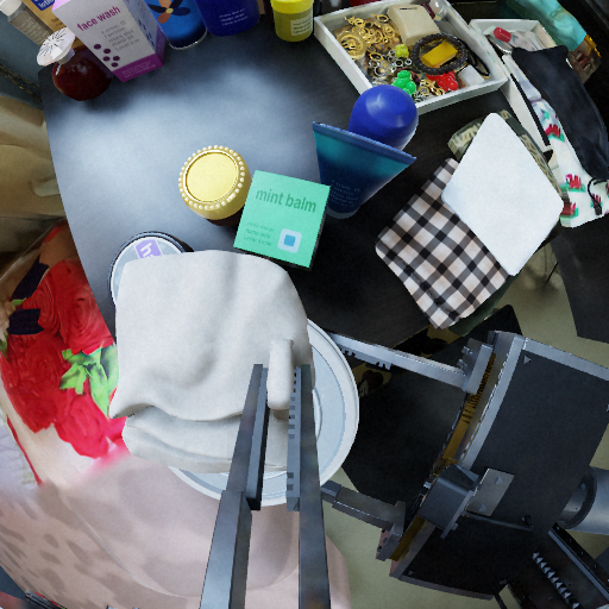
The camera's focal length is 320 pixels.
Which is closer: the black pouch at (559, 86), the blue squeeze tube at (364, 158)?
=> the blue squeeze tube
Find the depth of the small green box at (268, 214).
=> 17.5cm
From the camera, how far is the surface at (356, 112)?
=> 16.3cm
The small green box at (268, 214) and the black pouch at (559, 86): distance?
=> 33.4cm
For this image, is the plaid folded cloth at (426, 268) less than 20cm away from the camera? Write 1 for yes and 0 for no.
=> 0
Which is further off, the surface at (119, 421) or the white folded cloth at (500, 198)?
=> the surface at (119, 421)
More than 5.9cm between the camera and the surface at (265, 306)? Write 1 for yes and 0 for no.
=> 1
